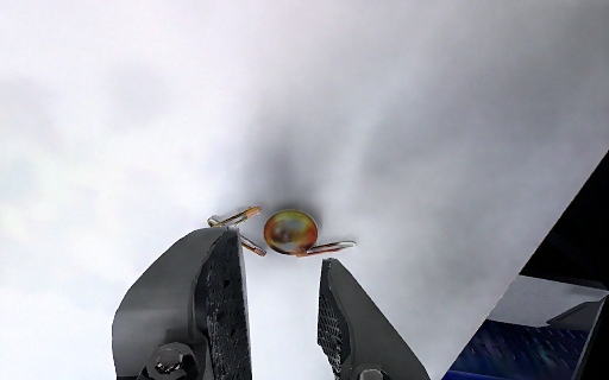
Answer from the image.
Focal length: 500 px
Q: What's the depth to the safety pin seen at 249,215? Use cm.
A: 17.5
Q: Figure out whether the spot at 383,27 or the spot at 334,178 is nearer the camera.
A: spot at 383,27
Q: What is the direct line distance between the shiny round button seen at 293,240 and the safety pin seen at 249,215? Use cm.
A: 1.8
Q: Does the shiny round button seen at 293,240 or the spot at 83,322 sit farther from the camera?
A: spot at 83,322
